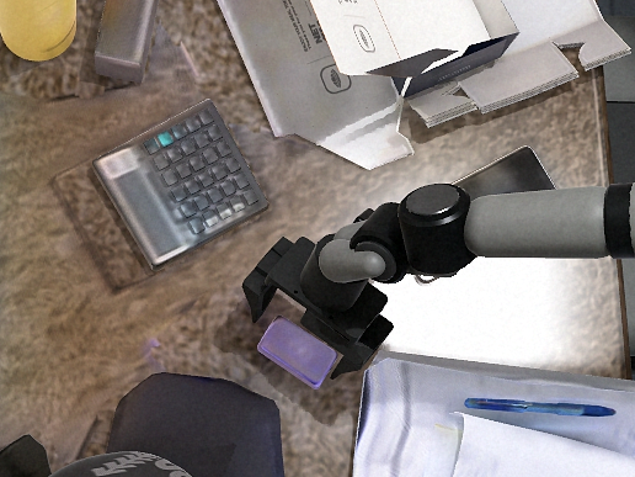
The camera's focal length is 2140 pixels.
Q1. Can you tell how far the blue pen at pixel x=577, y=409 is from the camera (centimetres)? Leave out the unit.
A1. 206

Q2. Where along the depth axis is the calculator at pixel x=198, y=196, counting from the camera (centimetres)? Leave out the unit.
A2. 210

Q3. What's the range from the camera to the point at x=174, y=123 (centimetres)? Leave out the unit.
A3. 212

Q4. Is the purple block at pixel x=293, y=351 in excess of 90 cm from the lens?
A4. Yes

